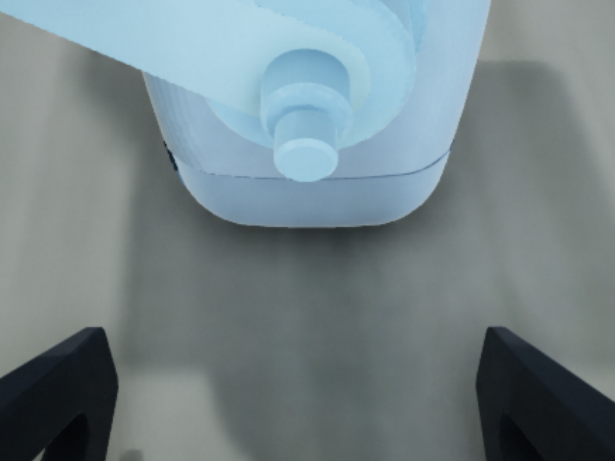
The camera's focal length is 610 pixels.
tool tip to the point at 289,312, distance please
2.6cm.

My fingers vs the point at 51,253: how far apart, left to right?
A: 5.7cm to the right B: 5.7cm to the left
B

How far is the fingertip position from the point at 301,405?
1.9cm.

Tool tip moves 5cm along its heading. Still short of the point at 51,253 afterwards?
A: Yes B: No
B

